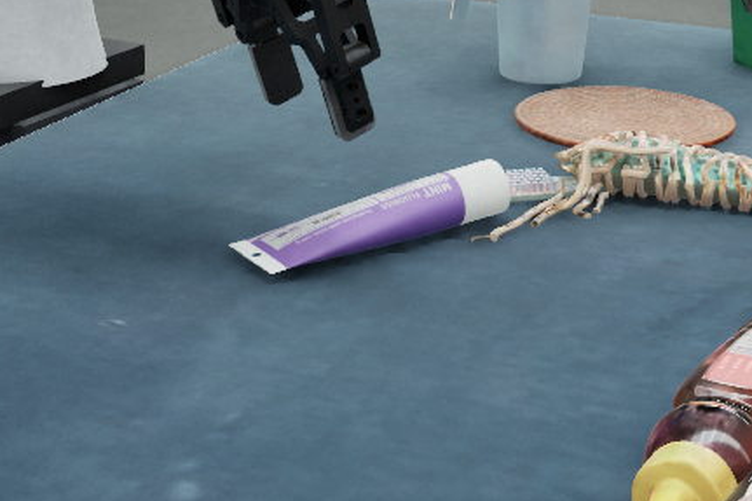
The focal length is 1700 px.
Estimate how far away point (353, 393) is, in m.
0.78
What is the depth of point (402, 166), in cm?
110.6
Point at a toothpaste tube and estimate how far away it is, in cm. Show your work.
Position in the image: (400, 219)
Opposite edges: (251, 260), (463, 194)
Size in pixels = √((463 − 251)² + (260 − 194)²) = 222 px
Real size ≈ 13.0 cm
Depth = focal length × real size / size in pixels = 1700 × 13.0 / 222 = 99.5 cm
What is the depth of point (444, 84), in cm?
130.2
